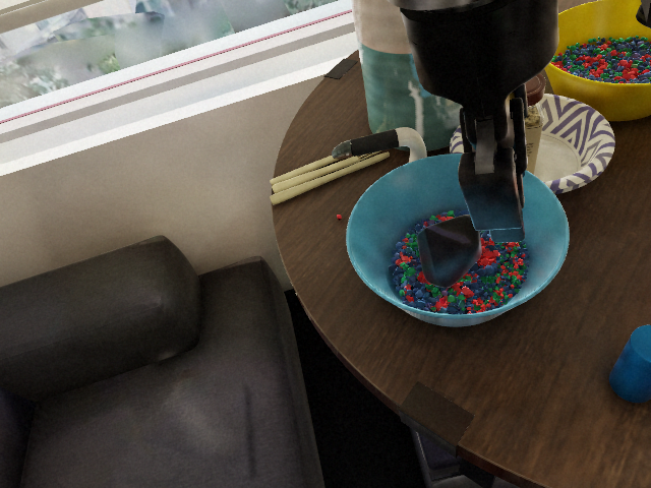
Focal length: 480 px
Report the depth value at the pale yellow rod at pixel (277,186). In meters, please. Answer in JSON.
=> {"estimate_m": 0.563}
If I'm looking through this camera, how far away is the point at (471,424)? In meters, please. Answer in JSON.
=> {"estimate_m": 0.356}
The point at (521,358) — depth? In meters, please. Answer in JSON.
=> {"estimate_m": 0.379}
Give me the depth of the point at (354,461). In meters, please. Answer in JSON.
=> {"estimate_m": 1.350}
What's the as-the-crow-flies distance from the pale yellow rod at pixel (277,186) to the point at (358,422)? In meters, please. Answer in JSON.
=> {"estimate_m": 1.051}
